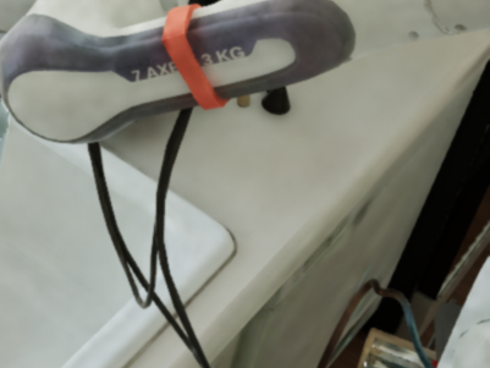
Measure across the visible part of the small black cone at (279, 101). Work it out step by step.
Actual size ≈ 3.3 cm
Opposite edges: (262, 105), (289, 99)
Apparent size = sqrt((289 - 262)^2 + (105 - 99)^2) = 28 px
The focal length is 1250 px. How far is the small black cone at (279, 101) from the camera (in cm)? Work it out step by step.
Depth = focal length * actual size / apparent size = 1250 * 3.3 / 28 = 147.3 cm
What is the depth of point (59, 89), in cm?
82.9
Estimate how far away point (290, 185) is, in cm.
142.9
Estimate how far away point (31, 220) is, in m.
1.48
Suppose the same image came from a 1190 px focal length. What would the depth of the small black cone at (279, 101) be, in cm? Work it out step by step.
Depth = focal length * actual size / apparent size = 1190 * 3.3 / 28 = 140.2 cm
